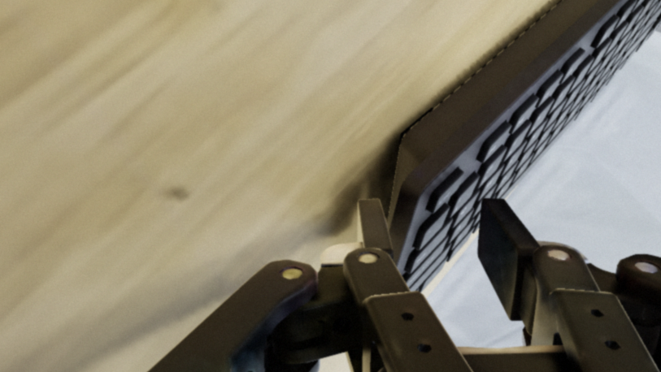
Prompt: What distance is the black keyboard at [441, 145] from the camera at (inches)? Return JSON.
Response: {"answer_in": 6.2}

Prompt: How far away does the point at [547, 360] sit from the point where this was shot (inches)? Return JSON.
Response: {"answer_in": 3.7}

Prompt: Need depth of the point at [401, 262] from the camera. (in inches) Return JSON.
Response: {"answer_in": 7.4}

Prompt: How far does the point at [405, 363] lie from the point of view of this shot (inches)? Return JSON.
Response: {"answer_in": 3.4}

